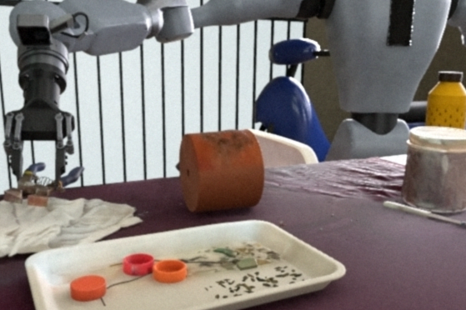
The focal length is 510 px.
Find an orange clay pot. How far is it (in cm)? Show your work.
Pixel: (225, 177)
Opposite edges: (218, 130), (225, 208)
Size in pixels = sqrt((225 - 218)^2 + (208 - 130)^2) = 78 px
Actual size: about 11.3 cm
Distance from the camera = focal length * actual size / size in pixels = 510 * 11.3 / 78 = 73.9 cm
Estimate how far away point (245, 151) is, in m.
0.716
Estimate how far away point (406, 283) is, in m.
0.535
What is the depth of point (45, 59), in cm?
76.4
